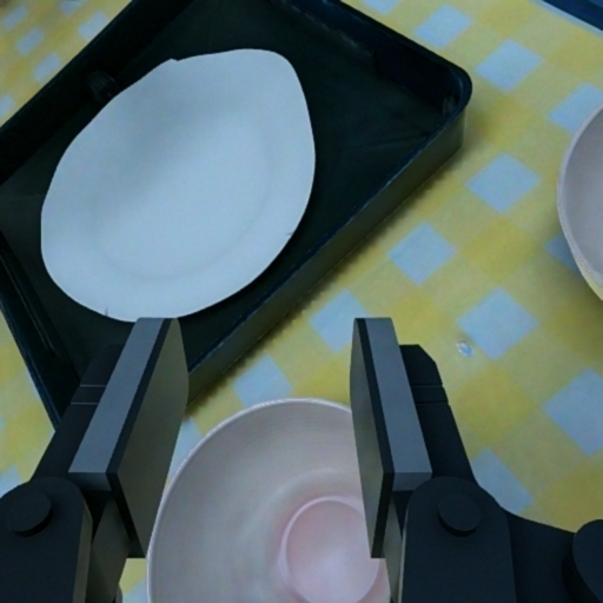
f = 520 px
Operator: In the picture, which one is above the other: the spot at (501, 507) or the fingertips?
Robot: The fingertips.
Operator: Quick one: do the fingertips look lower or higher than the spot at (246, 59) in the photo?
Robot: Lower.
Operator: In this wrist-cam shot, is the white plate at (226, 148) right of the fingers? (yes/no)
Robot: No.
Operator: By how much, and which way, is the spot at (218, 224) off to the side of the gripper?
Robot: Left 4.4 cm.
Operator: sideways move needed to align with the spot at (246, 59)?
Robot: Left 3.0 cm.
